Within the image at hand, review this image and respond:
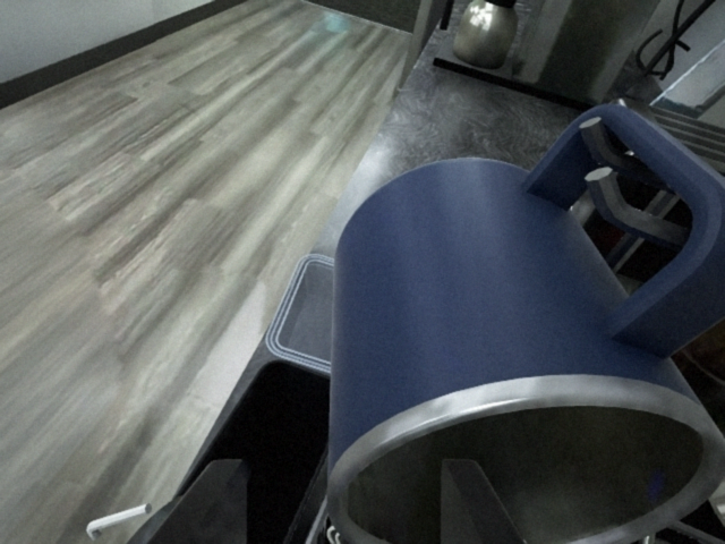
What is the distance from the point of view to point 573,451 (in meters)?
0.146

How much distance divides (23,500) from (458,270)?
1.293m

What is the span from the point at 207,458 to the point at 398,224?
0.587ft

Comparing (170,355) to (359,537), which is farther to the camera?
(170,355)

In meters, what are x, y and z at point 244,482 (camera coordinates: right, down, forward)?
(-0.024, 0.042, 0.093)

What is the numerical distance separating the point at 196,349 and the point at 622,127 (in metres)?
1.417

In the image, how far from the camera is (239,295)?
61.79 inches

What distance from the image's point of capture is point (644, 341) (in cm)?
9.1

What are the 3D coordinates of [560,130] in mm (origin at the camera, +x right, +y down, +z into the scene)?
(465, -332, 1083)

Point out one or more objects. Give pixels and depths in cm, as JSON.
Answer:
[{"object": "coffee pot", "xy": [492, 47], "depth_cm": 119.1}]

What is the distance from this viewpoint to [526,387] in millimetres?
81

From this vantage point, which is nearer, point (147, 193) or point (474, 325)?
point (474, 325)

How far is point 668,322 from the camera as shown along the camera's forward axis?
88mm

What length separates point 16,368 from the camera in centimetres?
122.5

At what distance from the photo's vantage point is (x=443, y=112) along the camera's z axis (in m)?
1.016

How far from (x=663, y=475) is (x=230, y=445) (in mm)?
222

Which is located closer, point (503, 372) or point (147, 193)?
point (503, 372)

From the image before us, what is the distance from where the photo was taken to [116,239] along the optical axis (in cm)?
163.7
